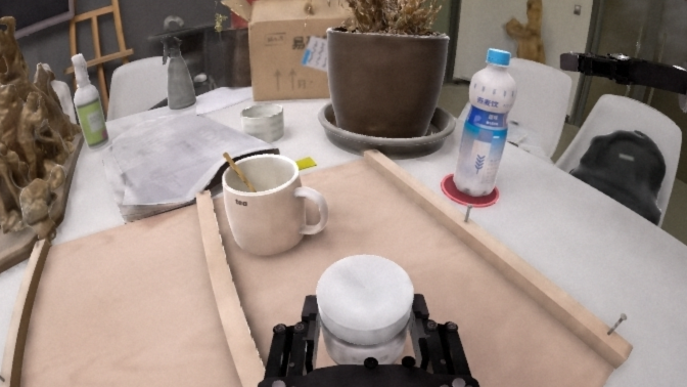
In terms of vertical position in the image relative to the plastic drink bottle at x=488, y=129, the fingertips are further down.
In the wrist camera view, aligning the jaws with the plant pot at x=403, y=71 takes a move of 6.9 cm to the right and 13.0 cm up.
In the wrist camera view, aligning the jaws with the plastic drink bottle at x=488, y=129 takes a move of 16.3 cm to the right and 6.0 cm up.
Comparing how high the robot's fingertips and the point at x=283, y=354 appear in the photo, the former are higher.
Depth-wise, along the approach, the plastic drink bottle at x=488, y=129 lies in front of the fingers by 23.4 cm.
